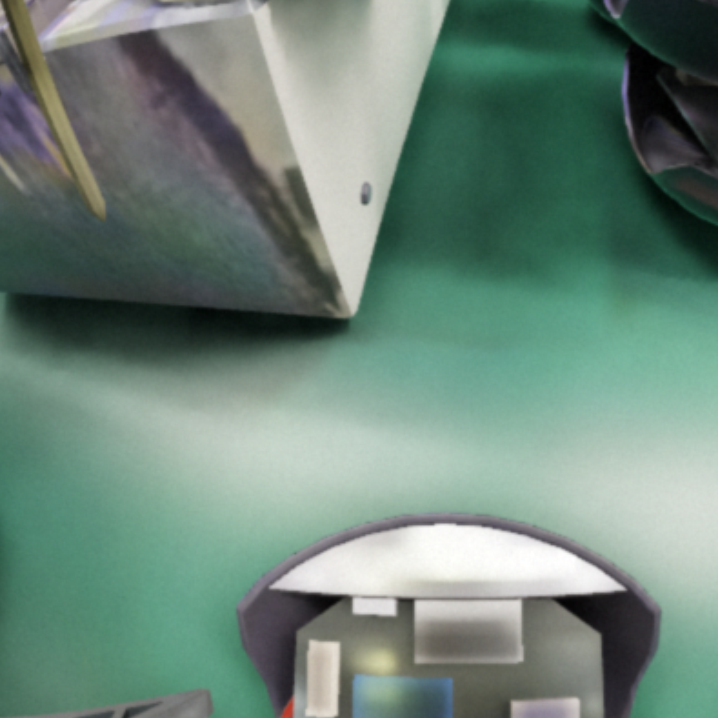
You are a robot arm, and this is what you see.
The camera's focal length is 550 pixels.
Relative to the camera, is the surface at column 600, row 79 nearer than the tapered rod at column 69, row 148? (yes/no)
No

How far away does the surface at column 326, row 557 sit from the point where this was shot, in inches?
3.2 in

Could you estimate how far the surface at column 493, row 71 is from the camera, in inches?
6.9 in

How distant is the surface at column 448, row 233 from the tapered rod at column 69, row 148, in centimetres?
10.1 cm

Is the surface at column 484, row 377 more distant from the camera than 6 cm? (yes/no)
Yes

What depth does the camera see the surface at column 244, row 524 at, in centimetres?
11.6 cm

